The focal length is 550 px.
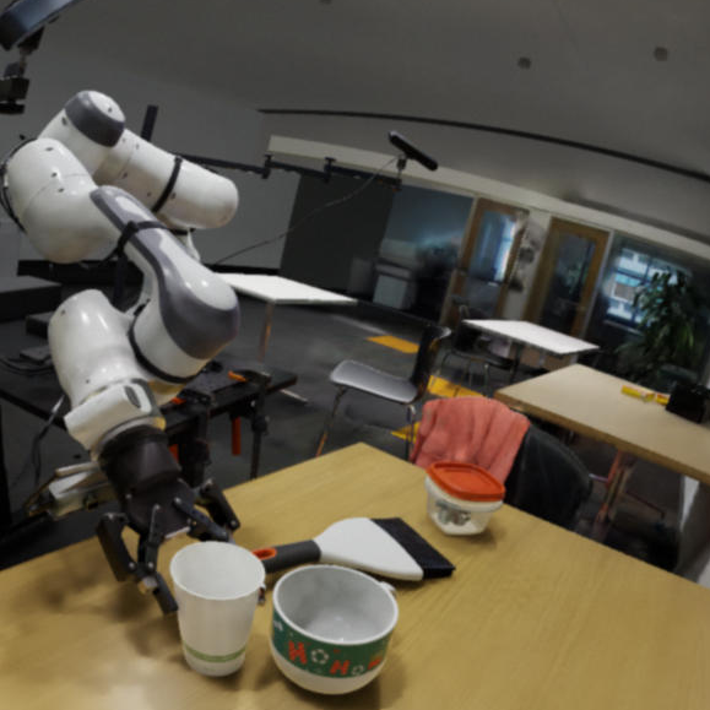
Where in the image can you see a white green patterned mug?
[315, 599]

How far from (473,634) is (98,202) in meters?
0.668

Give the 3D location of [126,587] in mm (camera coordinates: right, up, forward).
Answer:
(-266, -250, 545)

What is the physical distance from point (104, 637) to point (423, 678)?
0.333 m

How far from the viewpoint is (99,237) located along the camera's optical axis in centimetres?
58.7

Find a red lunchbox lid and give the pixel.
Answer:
[469,480]

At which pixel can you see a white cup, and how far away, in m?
(226, 623), 0.426 m

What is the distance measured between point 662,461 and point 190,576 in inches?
61.21

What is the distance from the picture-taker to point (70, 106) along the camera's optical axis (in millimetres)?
666

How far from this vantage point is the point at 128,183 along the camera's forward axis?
874 mm

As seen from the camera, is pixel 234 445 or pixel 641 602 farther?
pixel 234 445

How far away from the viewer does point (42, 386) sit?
3.087 ft

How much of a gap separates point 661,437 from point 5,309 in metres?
2.173

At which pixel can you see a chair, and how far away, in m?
[422, 380], 2.412 m

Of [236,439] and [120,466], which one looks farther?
[236,439]

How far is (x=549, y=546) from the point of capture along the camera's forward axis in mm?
825

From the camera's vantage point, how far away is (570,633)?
59.4cm

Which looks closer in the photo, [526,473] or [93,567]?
[93,567]

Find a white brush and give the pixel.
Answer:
(373, 547)

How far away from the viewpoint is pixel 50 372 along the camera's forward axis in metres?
0.970

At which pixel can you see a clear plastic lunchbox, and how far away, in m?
(445,519), 0.798 m

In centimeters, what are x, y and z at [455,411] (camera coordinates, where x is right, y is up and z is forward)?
(23.0, -12.8, 123.4)

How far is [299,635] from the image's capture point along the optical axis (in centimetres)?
41.9
